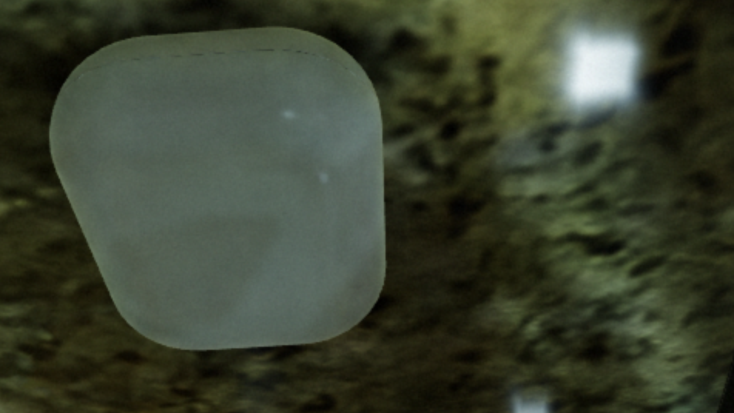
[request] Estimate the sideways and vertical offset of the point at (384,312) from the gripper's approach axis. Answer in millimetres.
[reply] right: 10 mm / down: 53 mm
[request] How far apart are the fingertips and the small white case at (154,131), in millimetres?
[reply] 40 mm
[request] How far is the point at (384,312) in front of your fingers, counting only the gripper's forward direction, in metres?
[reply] 0.078 m
